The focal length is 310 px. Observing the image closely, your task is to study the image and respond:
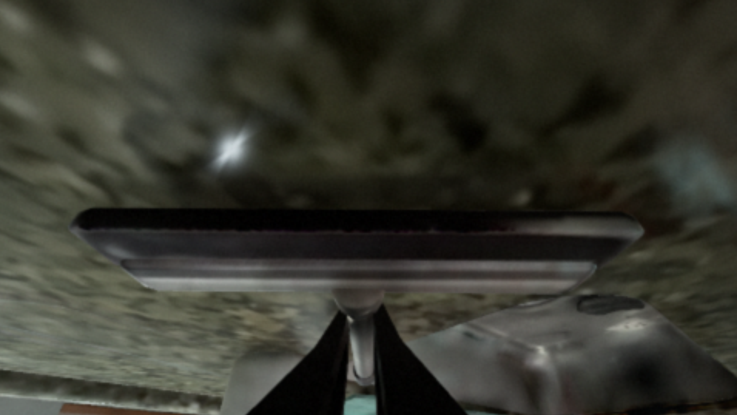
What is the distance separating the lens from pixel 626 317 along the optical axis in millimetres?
490

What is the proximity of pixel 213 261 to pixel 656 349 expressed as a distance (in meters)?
0.71

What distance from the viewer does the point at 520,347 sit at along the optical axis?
0.60 m

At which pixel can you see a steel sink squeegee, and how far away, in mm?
(534, 258), 86 mm

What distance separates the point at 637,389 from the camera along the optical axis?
510 millimetres

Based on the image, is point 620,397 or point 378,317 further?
point 620,397

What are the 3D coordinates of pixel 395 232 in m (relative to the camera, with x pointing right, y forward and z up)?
(0.007, 0.077, -0.006)

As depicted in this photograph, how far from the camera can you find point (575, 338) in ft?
1.86

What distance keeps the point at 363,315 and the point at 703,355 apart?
65.5 cm

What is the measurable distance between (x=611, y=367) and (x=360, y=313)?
2.200 feet

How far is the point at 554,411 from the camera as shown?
576 millimetres

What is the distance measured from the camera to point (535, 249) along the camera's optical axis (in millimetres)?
82

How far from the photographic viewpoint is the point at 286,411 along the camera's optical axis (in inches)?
2.78

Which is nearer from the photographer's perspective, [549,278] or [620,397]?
[549,278]

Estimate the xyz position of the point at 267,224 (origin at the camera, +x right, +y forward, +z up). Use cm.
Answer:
(-2.5, 7.7, -0.4)

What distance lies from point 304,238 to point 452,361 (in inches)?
19.69

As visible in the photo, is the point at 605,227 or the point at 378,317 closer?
the point at 605,227

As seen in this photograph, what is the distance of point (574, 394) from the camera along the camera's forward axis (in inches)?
22.51
